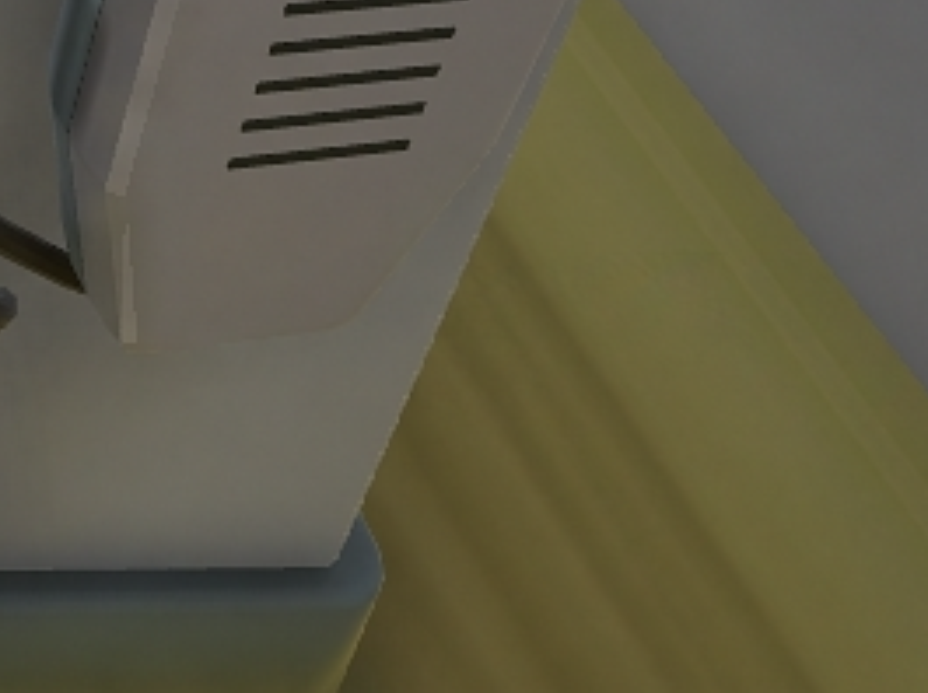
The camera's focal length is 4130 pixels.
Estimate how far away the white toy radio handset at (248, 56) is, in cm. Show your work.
Physical span ≈ 4.2 cm
Endpoints: (49, 61), (538, 49)
Span in pixels = √((538 - 49)² + (61 - 49)²) = 489 px
Depth = focal length · physical span / span in pixels = 4130 · 4.2 / 489 = 35.5 cm
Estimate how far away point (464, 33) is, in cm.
34.3
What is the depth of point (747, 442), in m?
0.507
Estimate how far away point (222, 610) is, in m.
0.434
